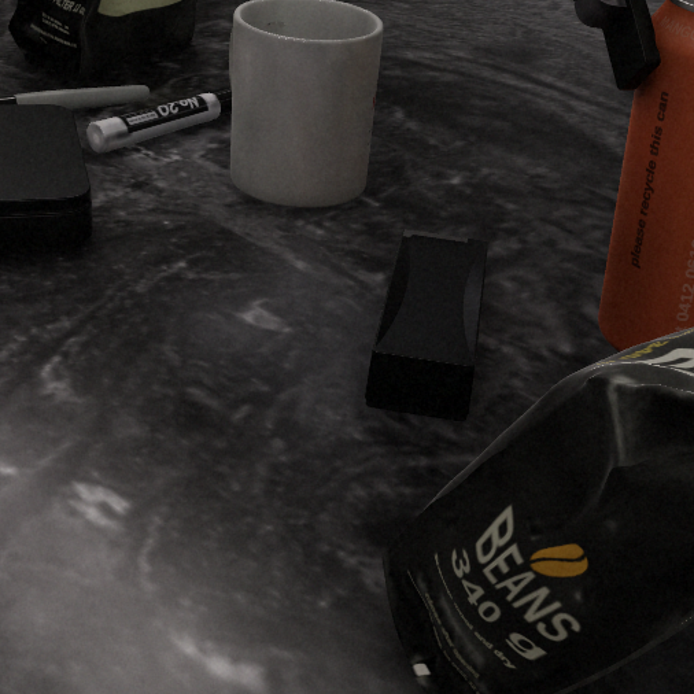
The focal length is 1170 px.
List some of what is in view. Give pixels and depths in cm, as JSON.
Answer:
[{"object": "white mug", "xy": [328, 73], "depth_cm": 61.6}, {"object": "black coffee bag", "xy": [516, 594], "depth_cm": 31.5}, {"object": "thick whiteboard marker", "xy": [113, 133], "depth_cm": 69.2}, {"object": "small black box", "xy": [424, 277], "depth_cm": 54.1}]

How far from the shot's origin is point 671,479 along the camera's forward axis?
0.262 m

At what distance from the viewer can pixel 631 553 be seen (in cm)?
27.9

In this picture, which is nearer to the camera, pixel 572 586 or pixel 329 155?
pixel 572 586

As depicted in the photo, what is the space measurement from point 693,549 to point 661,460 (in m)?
0.025

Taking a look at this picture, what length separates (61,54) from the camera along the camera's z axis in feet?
2.616

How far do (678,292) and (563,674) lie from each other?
20.9cm

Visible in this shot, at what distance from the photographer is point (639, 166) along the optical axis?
0.467m

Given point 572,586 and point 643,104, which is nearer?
point 572,586

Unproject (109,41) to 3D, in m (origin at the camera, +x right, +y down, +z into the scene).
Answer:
(-0.165, -0.211, 0.815)

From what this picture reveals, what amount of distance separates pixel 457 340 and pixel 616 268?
0.075 meters

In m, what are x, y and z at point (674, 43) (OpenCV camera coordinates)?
(0.122, -0.113, 0.435)

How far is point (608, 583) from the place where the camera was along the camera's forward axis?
11.38 inches

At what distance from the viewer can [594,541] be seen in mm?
286

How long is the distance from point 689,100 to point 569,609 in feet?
0.726

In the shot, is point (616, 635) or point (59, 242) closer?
point (616, 635)

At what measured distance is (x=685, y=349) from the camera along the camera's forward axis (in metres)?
0.310

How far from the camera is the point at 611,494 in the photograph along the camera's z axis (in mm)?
277
